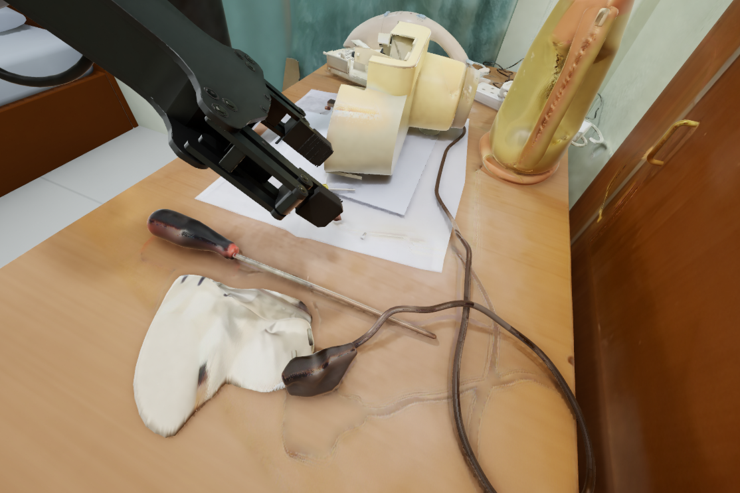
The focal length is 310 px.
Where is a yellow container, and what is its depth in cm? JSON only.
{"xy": [563, 70], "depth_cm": 38.5}
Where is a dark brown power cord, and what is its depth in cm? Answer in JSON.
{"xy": [307, 381], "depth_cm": 25.2}
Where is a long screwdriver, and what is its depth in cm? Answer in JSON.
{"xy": [177, 225], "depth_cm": 35.3}
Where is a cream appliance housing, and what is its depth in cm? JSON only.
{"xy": [399, 81], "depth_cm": 37.8}
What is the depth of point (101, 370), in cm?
27.7
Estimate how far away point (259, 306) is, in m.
0.322
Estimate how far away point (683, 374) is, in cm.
25.4
